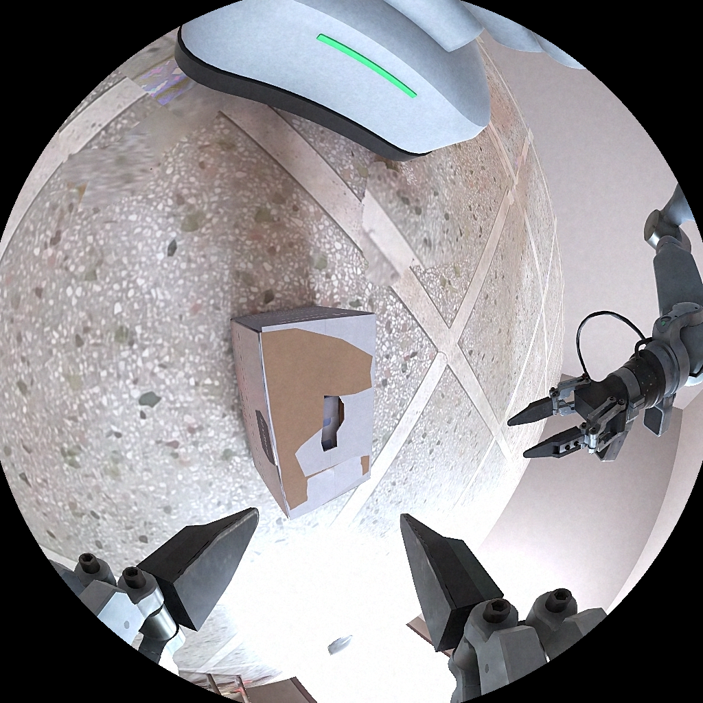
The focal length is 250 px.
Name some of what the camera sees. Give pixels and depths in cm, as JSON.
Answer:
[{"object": "large cardboard box", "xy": [289, 416], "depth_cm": 27.8}]

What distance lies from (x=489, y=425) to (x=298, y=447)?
1.240m

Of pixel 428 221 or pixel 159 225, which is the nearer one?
pixel 159 225

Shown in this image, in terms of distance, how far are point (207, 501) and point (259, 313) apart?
37.7 centimetres

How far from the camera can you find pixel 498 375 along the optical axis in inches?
43.35

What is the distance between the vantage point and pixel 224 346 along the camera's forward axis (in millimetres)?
362

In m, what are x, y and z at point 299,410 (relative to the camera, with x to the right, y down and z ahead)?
(-0.060, 0.068, 0.285)

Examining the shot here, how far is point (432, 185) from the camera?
56.7 cm

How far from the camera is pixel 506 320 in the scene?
1.045m

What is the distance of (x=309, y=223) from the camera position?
0.401m

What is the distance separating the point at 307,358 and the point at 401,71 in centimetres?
39.7

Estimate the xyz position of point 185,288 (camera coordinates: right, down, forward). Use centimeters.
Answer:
(-24.2, -9.1, 30.6)

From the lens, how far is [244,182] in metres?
0.316

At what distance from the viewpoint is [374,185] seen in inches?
18.13

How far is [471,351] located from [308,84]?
89.3 centimetres

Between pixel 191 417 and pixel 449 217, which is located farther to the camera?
pixel 449 217

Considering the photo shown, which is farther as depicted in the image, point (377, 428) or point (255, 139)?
point (377, 428)

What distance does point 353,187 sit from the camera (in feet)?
1.423
